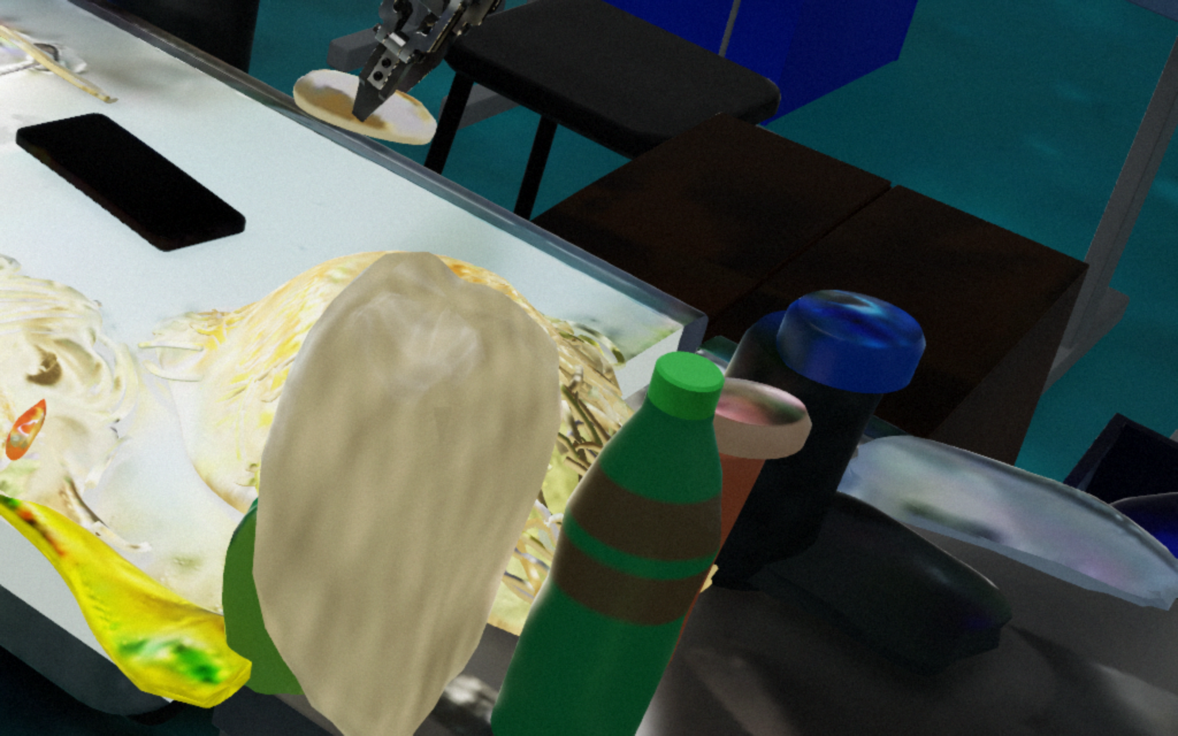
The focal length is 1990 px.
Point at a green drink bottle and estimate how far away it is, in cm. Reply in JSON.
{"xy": [598, 610], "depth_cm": 86.7}
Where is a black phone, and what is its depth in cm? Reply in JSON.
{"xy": [150, 183], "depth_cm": 127.2}
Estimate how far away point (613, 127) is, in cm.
217.5
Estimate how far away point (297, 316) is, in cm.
106.9
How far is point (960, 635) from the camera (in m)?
1.042
